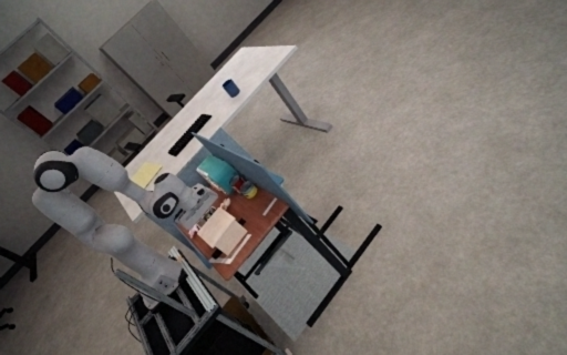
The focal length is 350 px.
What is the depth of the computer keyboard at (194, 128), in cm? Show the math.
True size ≈ 36.0 cm
Edges: (171, 155), (207, 114)
Size in pixels = √((207 − 171)² + (155 − 114)²) = 55 px
Depth = focal length × true size ÷ size in pixels = 350 × 36.0 ÷ 55 = 229.1 cm
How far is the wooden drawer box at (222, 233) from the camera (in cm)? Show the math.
True size ≈ 16.8 cm
Edges: (207, 220), (236, 245)
Size in pixels = √((236 − 207)² + (245 − 220)²) = 38 px
Depth = focal length × true size ÷ size in pixels = 350 × 16.8 ÷ 38 = 154.7 cm
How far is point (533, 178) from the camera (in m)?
1.66
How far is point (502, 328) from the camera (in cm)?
135.8
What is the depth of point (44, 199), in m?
1.17
